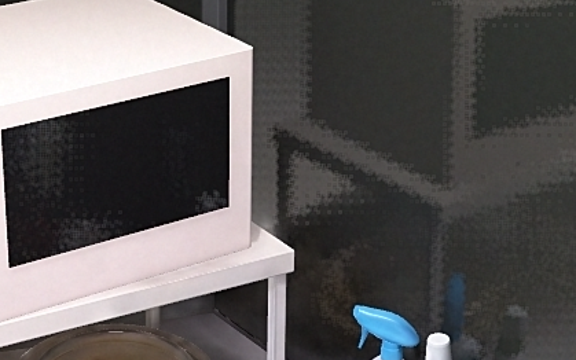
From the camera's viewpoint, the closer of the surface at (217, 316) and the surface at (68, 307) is the surface at (68, 307).
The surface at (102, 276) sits 2.0 m from the camera.
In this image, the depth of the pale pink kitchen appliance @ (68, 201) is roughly 1.9 m.
